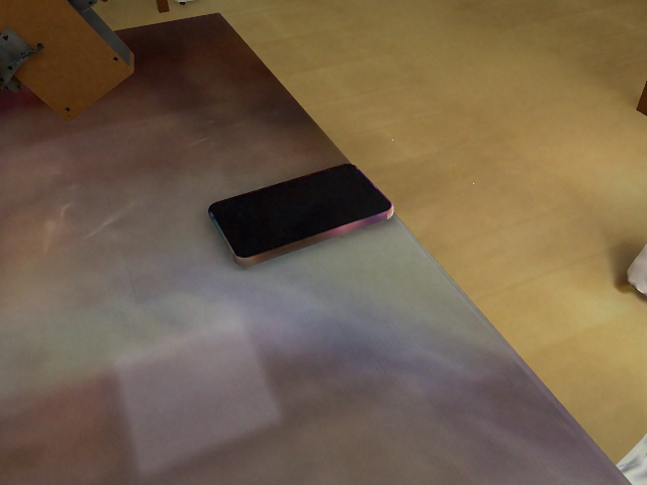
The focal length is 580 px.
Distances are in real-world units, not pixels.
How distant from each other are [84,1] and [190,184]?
0.188 metres

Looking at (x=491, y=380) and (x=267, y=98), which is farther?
(x=267, y=98)

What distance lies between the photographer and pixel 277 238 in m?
0.512

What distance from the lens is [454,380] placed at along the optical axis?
1.344ft

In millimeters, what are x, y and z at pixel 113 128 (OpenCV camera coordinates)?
(-245, -133, 683)

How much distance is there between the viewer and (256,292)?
478mm

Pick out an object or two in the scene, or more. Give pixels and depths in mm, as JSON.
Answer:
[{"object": "smartphone", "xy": [274, 218], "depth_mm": 533}]

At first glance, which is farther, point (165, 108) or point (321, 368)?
point (165, 108)

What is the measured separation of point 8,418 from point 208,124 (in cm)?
39.6

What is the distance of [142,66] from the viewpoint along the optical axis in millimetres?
810

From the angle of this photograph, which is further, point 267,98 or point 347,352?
point 267,98

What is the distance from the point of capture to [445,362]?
422 millimetres

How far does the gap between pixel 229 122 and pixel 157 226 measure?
19.5 centimetres

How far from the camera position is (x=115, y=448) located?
37.7 centimetres

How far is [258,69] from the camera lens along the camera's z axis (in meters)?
0.795

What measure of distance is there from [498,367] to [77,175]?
45.9cm

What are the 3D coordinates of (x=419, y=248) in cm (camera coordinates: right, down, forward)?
(8.4, 0.5, 51.5)

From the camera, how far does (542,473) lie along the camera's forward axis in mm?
358
